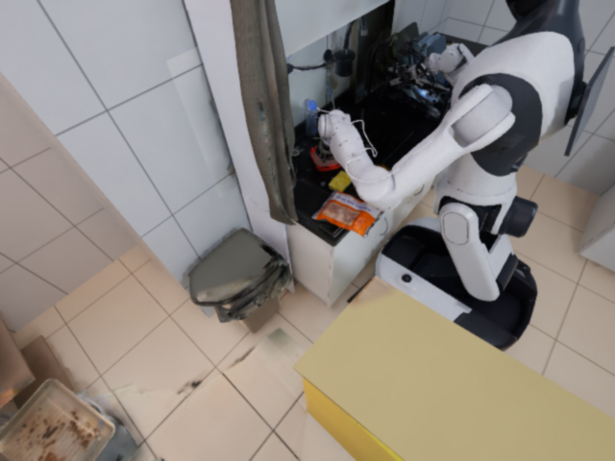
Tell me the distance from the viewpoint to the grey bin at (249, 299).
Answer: Measured from the camera, the grey bin at (249, 299) is 1.25 metres away.
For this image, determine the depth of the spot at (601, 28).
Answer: Relative to the camera, the spot at (601, 28) sits at a depth of 1.69 metres.
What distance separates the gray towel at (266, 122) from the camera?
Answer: The gray towel at (266, 122) is at a depth of 0.79 metres.
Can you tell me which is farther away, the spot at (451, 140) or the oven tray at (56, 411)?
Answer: Of the spot at (451, 140) and the oven tray at (56, 411), the one sitting further away is the oven tray at (56, 411).
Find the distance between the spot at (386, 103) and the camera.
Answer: The distance from the camera to the spot at (386, 103) is 1.61 metres.
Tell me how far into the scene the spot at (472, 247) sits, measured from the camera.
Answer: The camera sees the spot at (472, 247) at a depth of 1.15 metres.
